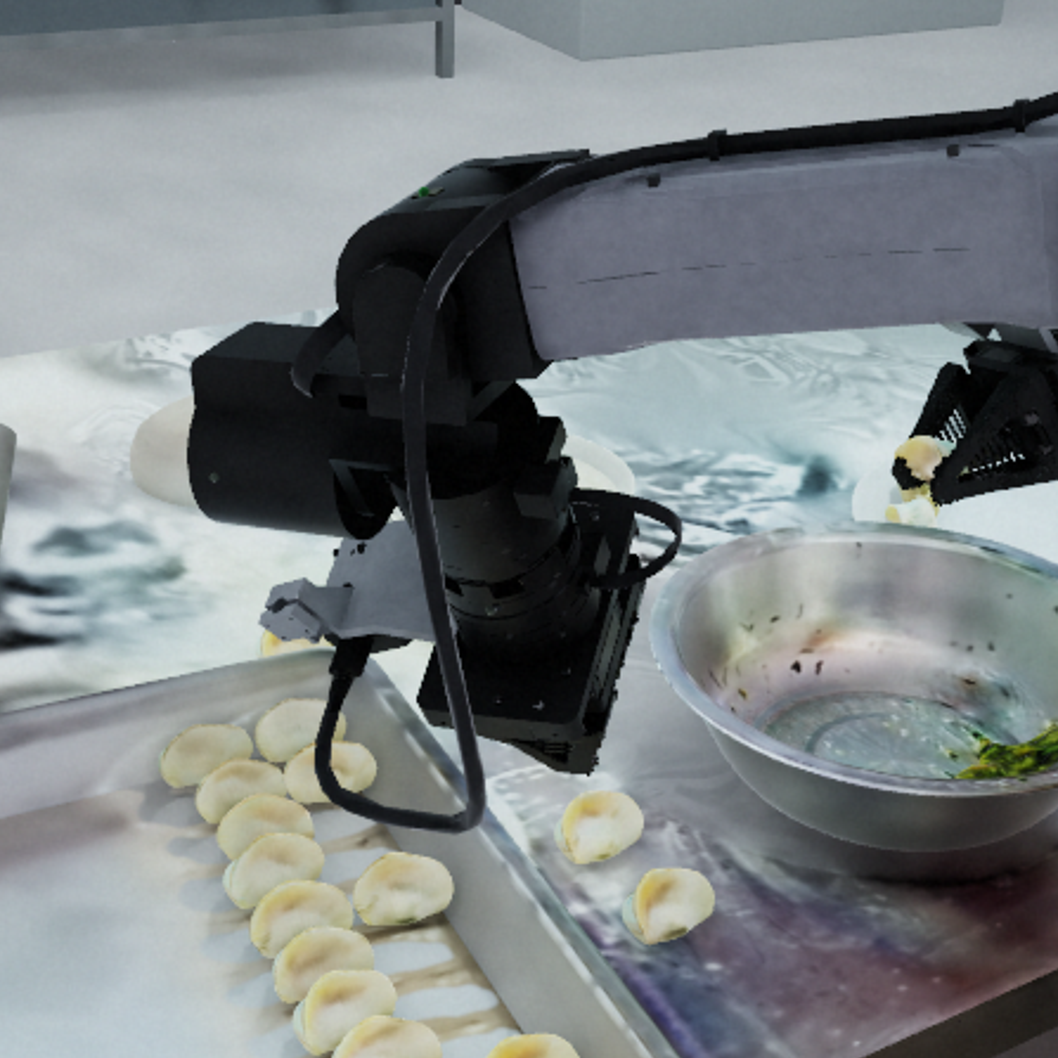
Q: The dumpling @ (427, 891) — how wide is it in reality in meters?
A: 0.050 m
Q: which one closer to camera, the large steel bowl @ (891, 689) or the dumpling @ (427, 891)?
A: The dumpling
